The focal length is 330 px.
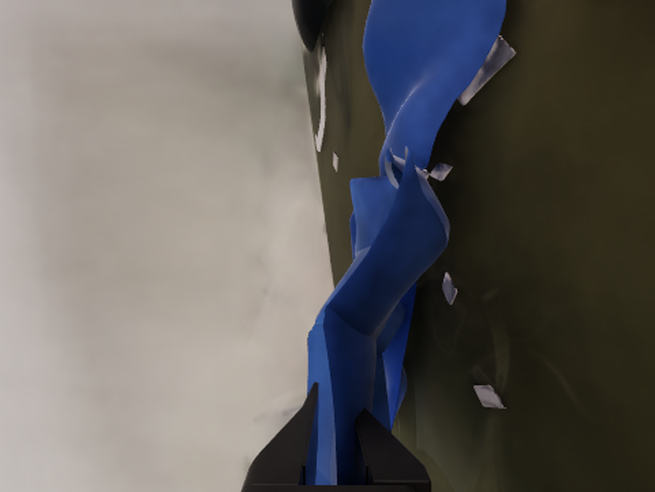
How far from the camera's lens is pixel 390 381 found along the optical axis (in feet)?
1.22

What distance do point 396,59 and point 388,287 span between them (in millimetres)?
221

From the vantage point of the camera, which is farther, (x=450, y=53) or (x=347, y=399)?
(x=450, y=53)

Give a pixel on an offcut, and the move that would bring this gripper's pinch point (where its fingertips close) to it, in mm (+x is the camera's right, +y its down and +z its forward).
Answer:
[491, 397], offset (125, 33, 65)

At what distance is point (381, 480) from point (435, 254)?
13.0 centimetres

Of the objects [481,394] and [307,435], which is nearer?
[307,435]

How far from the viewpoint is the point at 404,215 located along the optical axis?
0.568 feet

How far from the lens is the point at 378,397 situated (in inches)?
11.78

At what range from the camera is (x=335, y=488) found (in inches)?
4.35

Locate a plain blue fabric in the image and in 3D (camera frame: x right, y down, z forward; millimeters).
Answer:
[386, 245], at (30, 0, 167)

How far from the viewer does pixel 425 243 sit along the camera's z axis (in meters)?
0.19

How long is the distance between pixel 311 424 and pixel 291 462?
26 millimetres

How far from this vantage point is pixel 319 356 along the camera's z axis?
0.785 feet

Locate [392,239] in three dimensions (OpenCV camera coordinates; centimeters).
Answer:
(3.3, -0.3, 16.9)

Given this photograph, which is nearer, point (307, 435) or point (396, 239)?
point (307, 435)

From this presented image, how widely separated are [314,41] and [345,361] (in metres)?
0.61

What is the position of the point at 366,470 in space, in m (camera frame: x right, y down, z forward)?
(0.014, 0.083, 0.122)

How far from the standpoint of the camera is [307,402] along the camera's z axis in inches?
6.57

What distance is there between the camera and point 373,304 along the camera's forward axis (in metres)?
0.17
